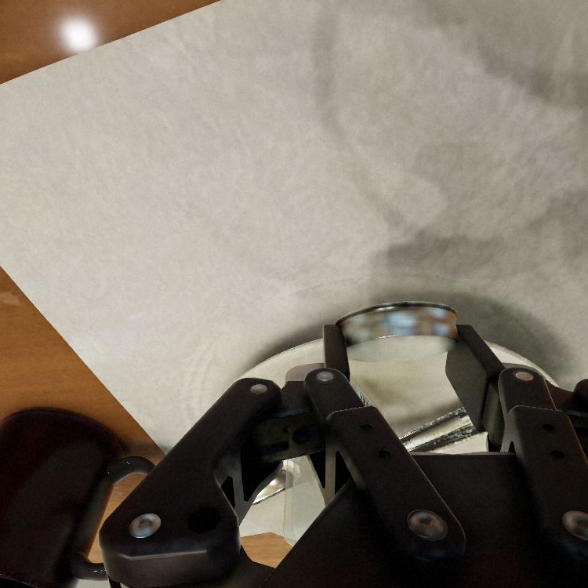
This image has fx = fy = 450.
Calculate the distance from the spot at (x=347, y=65) to the black mug @ (x=3, y=533). Measure in mm. Estimated: 264 millimeters.
How far is it from the spot at (x=8, y=186) over to the spot at (x=298, y=379)? Measure in mm. 153 millimeters
i need the depth for the black mug @ (x=3, y=533)
Measure in mm. Maybe 223 millimeters.
Check whether the spot at (x=8, y=186) lies at a greater depth than the spot at (x=347, y=65). yes
Quick one: depth of the spot at (x=298, y=379)? Measure in mm. 134 millimeters.
The spot at (x=117, y=68) — depth? Measure in mm. The camera is 171 millimeters from the spot at (x=117, y=68).
